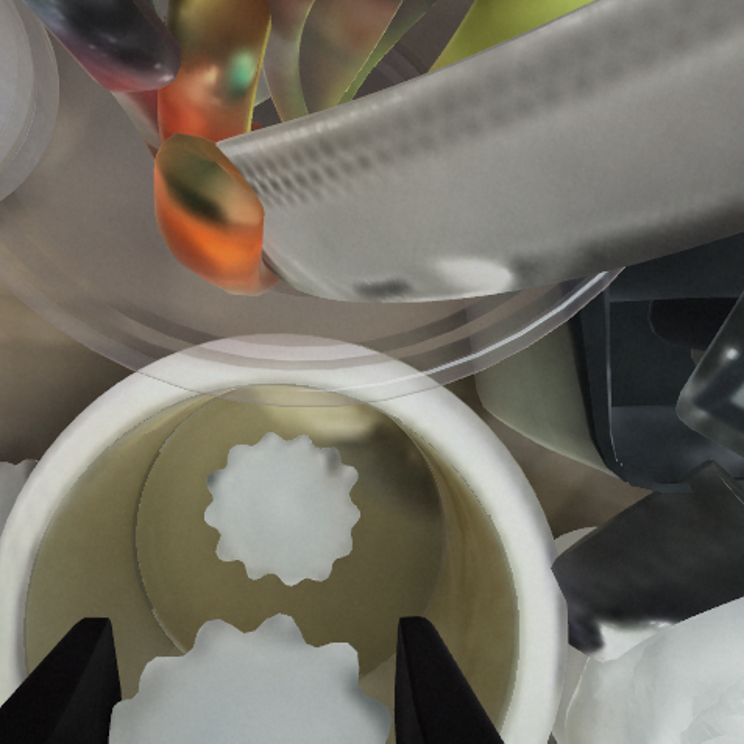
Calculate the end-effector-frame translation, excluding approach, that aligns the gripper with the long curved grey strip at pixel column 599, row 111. right: 3.1 centimetres, then up: 5.8 centimetres
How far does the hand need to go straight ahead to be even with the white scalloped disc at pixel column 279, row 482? approx. 8.1 centimetres
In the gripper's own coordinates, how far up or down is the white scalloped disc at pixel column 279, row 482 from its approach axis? down: 4.2 centimetres
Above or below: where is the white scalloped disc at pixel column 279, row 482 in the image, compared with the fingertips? above
